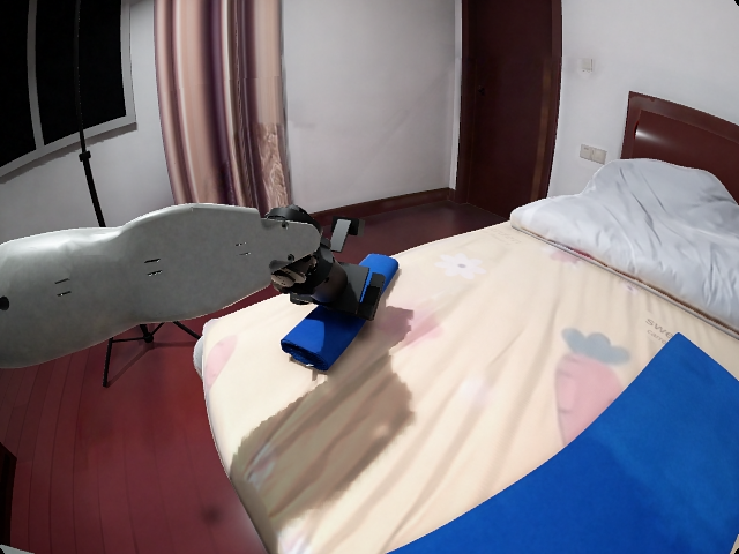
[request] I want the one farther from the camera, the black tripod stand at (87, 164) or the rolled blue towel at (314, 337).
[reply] The black tripod stand.
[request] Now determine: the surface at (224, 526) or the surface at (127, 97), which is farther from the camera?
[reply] The surface at (127, 97).
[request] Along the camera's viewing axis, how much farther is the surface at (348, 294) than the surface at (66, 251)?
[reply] Around 260 millimeters.
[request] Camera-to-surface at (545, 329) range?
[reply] Around 454 millimeters.
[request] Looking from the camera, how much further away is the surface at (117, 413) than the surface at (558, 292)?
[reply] Around 265 millimeters.
